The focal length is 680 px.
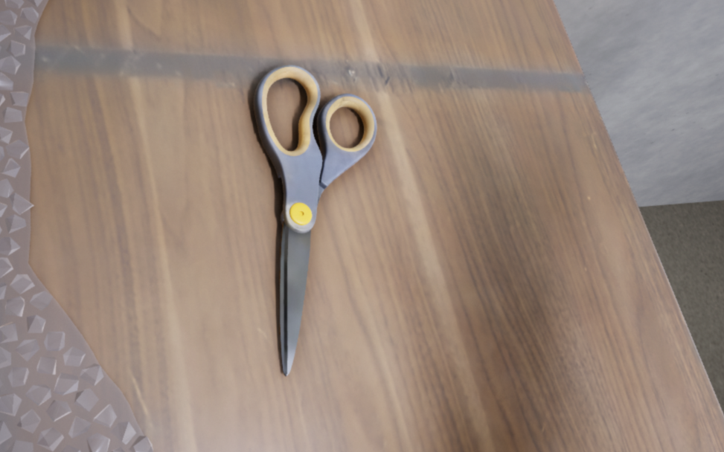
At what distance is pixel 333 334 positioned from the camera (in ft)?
1.284

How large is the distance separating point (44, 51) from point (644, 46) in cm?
92.5

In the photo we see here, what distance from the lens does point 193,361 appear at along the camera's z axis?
13.77 inches

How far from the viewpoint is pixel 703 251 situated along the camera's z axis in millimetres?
2011

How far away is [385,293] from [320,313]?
0.047m

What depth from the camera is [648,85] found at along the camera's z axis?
118.7 centimetres

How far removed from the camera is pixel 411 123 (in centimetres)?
48.5

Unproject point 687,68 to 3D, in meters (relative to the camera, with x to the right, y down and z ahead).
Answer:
(0.559, -0.271, 1.166)

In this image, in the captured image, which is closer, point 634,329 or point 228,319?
point 228,319

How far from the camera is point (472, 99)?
523 millimetres

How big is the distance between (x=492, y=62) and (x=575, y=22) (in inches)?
17.58

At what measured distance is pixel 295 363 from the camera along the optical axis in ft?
1.227

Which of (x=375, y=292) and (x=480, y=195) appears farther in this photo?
(x=480, y=195)

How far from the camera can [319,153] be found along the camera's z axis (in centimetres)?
42.3

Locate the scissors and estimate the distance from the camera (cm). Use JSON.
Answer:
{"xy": [301, 203], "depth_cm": 40.3}

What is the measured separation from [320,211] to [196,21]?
14.9cm

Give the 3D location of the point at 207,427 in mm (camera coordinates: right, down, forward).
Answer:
(-77, 101, 340)
